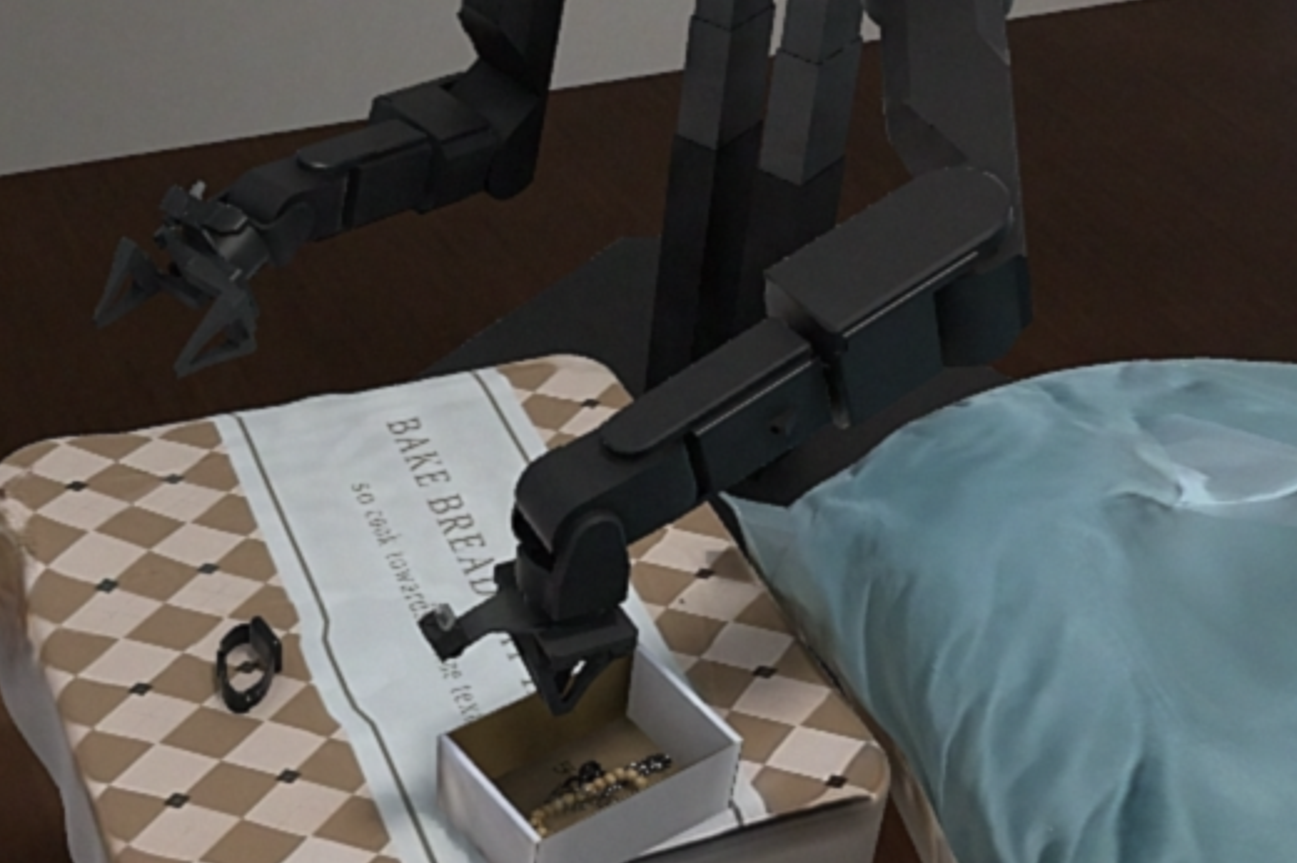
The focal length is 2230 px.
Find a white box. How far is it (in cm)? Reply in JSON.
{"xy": [614, 722], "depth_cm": 169.5}
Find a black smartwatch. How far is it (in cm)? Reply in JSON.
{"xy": [248, 634], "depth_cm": 174.4}
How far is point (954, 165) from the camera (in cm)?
156.6
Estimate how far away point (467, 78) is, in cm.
219.7
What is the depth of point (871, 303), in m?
1.44
